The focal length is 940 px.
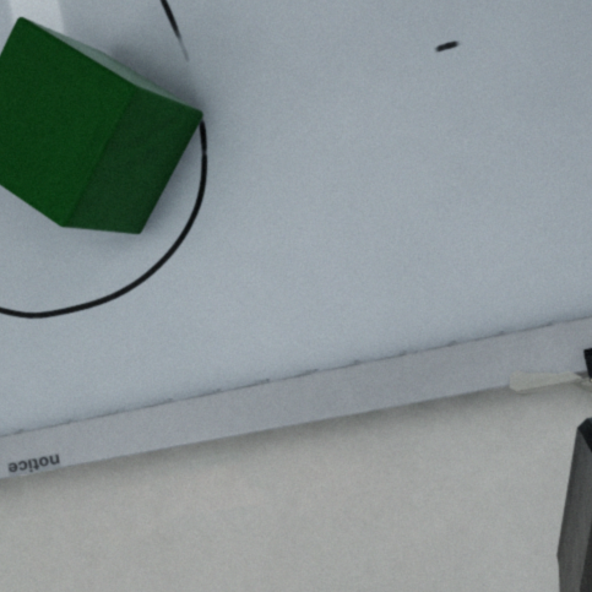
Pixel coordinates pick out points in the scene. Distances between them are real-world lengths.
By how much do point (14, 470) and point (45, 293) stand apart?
0.065 metres

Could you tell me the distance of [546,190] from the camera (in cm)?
28.0

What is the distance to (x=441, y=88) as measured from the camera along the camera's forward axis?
290mm

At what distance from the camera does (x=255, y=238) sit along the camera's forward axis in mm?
312

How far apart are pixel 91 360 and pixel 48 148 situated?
8.5cm

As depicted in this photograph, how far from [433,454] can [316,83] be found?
0.413 feet

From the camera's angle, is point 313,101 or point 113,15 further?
point 113,15

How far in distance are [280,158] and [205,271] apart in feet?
0.150

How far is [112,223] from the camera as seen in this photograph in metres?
0.303

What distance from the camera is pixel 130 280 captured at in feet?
1.076

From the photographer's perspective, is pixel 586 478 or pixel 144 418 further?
pixel 144 418

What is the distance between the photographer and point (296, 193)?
12.08 inches

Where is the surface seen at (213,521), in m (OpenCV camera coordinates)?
(-0.029, 0.080, 0.333)

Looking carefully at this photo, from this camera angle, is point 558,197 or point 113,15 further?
point 113,15

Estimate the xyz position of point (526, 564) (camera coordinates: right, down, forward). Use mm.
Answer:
(72, 84, 297)

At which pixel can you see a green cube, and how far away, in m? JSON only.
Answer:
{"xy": [75, 114], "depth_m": 0.278}

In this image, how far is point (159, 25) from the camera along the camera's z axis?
0.323m

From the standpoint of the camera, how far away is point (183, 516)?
0.337 m
